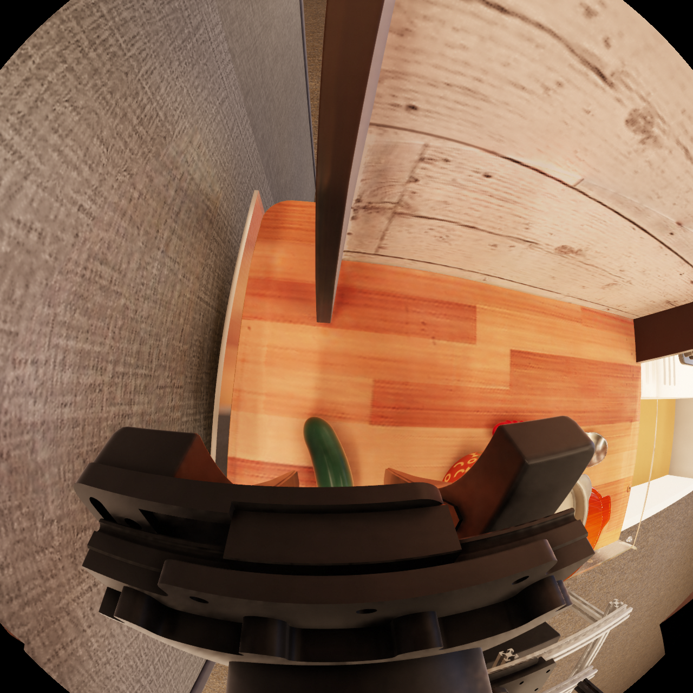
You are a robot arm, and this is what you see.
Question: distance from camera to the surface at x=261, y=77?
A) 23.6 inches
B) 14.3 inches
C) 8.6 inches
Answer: C

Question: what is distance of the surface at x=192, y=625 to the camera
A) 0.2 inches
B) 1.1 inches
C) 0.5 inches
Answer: B

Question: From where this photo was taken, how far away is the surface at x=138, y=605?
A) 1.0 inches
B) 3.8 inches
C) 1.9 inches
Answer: A

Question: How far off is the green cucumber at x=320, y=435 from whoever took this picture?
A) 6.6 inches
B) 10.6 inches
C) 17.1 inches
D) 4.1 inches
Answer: A

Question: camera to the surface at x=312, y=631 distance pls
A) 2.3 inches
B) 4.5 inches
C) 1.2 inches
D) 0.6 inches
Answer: C

